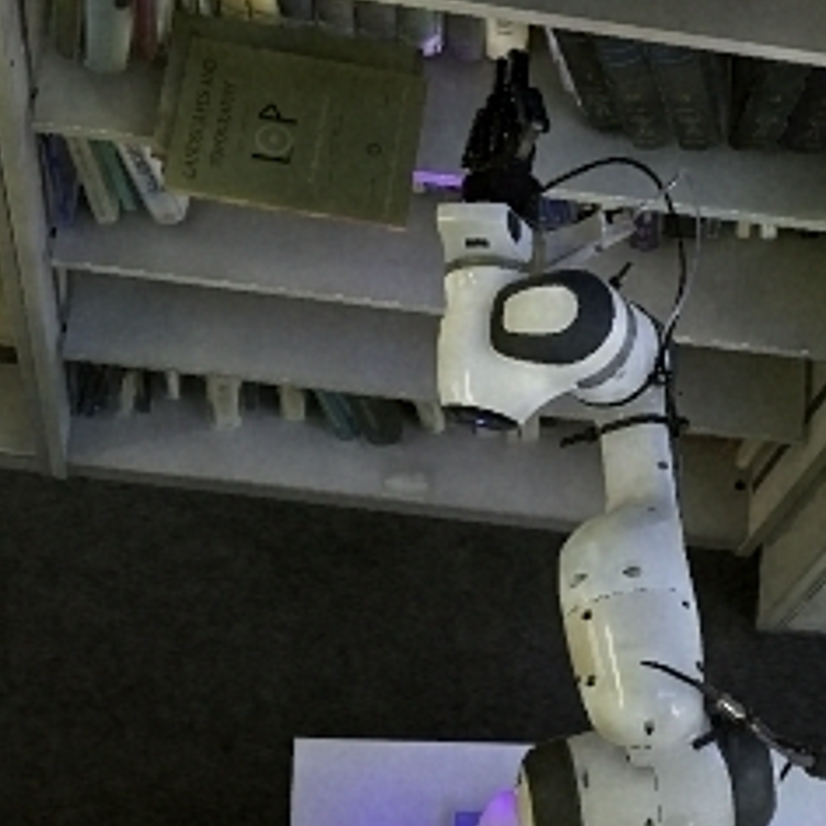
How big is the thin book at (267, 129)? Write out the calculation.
Actual size ≈ 23.5 cm
Opposite edges: (179, 115), (415, 154)
Apparent size = √((415 - 179)² + (154 - 115)²) = 239 px
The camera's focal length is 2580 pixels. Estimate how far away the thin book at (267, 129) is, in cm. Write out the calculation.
Depth = focal length × actual size / apparent size = 2580 × 23.5 / 239 = 253.7 cm
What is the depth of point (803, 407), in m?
3.332
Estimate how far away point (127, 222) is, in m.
2.950
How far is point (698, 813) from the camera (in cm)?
209.5
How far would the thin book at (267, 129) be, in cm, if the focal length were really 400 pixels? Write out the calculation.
Depth = focal length × actual size / apparent size = 400 × 23.5 / 239 = 39.3 cm
